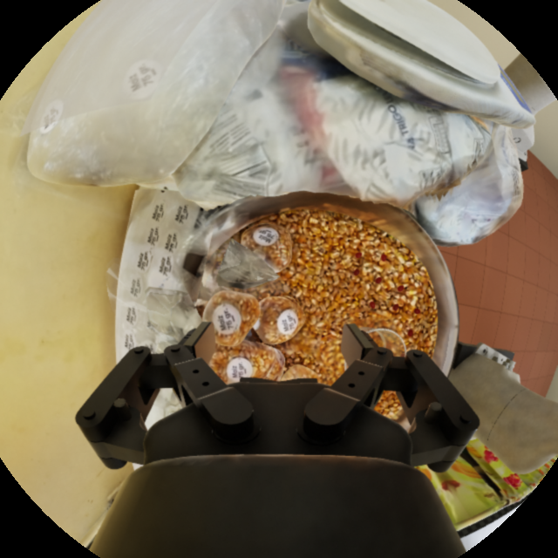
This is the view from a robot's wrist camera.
Give me the direct distance from the clear plastic bag at pixel <126, 79> to the point at <468, 153>. In millimeters, please. Number only.
240
Estimate the camera's range to the clear plastic bag at pixel <126, 79>. In millimeters, please. Number only.
65
How far from the camera would you say the filled kernel bag at pixel <217, 268> is (millimeters)? Number only.
244
